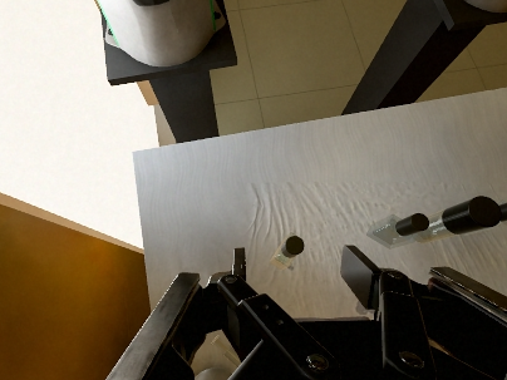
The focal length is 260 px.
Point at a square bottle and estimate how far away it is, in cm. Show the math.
Position in the image: (387, 230)
Opposite edges: (375, 222), (410, 243)
Apparent size = √((410 - 375)² + (243 - 222)²) = 41 px
Physical size ≈ 4.6 cm
Depth = focal length · physical size / apparent size = 260 · 4.6 / 41 = 29.2 cm
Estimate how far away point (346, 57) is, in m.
1.413
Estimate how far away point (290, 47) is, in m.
1.426
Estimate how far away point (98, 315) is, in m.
0.330
